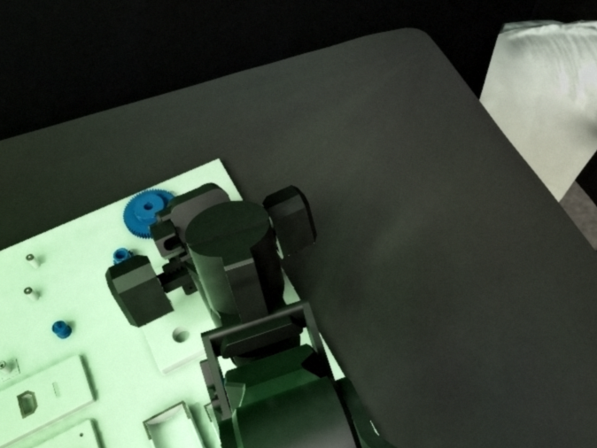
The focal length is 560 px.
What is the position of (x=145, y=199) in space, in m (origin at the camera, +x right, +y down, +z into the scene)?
(-0.170, -0.027, 0.625)

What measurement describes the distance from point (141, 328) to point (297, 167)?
0.847 feet

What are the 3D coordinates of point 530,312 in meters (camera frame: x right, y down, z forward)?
(0.236, 0.090, 0.566)

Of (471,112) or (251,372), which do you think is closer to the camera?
(251,372)

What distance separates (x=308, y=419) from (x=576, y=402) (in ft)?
1.412

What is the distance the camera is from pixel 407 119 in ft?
2.327

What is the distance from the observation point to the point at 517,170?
2.168ft

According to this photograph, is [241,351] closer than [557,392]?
Yes

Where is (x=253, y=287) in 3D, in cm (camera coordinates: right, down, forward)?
(-2.9, 4.1, 35.9)

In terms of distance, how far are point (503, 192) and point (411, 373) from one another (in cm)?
24.7

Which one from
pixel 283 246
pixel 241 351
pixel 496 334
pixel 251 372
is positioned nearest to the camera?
pixel 251 372

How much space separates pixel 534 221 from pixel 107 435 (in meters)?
0.492

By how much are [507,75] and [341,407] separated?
4.588ft

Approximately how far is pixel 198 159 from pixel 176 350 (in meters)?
0.250

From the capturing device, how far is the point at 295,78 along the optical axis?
0.756 m

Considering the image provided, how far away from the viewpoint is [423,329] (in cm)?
55.9

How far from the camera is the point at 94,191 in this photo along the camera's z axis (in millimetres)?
669

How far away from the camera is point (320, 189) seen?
0.658 meters

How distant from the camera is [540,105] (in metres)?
1.422

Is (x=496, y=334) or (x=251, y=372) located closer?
(x=251, y=372)

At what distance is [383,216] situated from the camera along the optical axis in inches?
24.91

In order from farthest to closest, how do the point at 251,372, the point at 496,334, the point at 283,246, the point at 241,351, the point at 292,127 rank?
1. the point at 292,127
2. the point at 496,334
3. the point at 283,246
4. the point at 241,351
5. the point at 251,372

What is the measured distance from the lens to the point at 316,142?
696 millimetres
